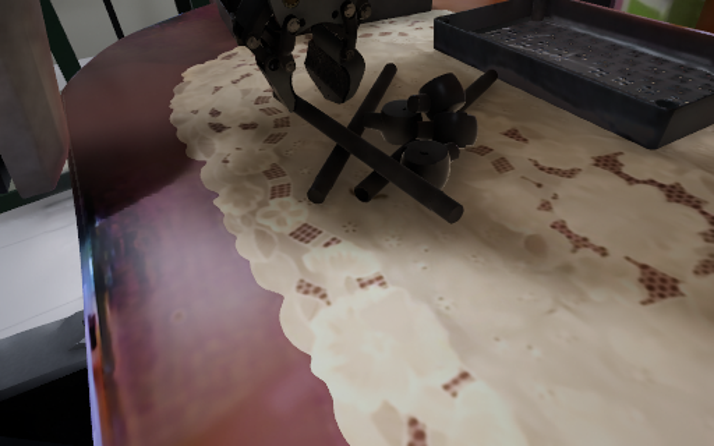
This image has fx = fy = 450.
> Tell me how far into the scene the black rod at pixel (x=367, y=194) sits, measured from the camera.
31.1 cm
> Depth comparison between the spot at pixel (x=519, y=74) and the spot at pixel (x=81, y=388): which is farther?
The spot at pixel (x=81, y=388)
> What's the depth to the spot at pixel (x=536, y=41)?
51.2 cm
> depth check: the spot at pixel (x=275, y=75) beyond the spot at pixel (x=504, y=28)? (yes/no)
No
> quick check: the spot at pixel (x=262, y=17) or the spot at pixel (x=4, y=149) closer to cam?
The spot at pixel (x=4, y=149)
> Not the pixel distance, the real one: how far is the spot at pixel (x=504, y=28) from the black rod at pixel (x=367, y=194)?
37.0 cm
